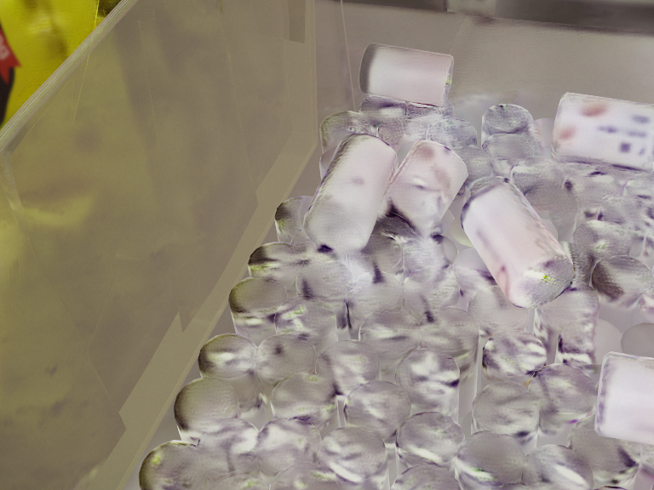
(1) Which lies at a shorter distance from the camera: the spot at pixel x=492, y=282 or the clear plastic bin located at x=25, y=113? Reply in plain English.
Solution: The clear plastic bin located at x=25, y=113, by the look of it.
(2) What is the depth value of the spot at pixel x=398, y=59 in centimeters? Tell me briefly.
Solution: Estimated at 36.5 centimetres.
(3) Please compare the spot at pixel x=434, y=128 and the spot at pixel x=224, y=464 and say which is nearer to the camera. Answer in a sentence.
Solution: That's the spot at pixel x=224, y=464.
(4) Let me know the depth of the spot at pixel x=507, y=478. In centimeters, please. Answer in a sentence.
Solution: That's 24.9 centimetres.
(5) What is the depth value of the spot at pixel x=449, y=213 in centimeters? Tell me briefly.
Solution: Close to 32.9 centimetres.
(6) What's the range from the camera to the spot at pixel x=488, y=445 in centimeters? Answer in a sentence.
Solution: It's about 25.7 centimetres away.
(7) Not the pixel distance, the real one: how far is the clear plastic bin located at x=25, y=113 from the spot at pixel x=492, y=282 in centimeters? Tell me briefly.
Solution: 16.4 centimetres or so.
